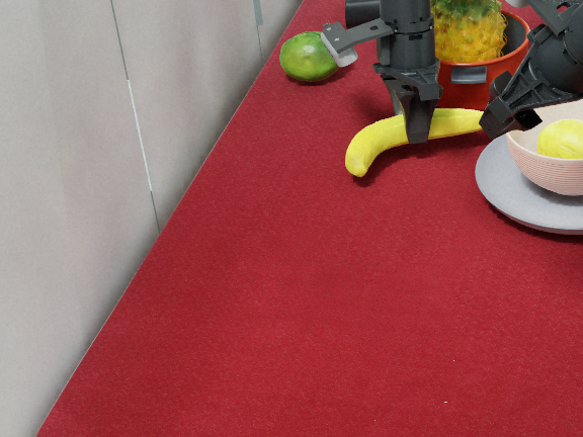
<question>How far is the point at (549, 407) away from the yellow banana located at (393, 130)?</question>
<answer>0.44 meters</answer>
<question>I want to know how far the yellow banana located at (393, 130) is from the camera.</question>
<answer>1.60 meters</answer>
<question>Which one is less deep in the scene, the point at (109, 313) or the point at (559, 399)?</question>
<answer>the point at (559, 399)</answer>
<question>Q: distance between the point at (226, 124) and the point at (491, 295)?</question>
<answer>0.53 meters</answer>
<question>How far is the point at (549, 407) from me, looking through this camera?</question>
<answer>1.28 meters</answer>
<question>How far is the point at (226, 124) from me, looking through this camera?</question>
<answer>1.82 meters</answer>
<question>What's the distance to the point at (171, 267) from the camera position?</question>
<answer>1.51 meters</answer>
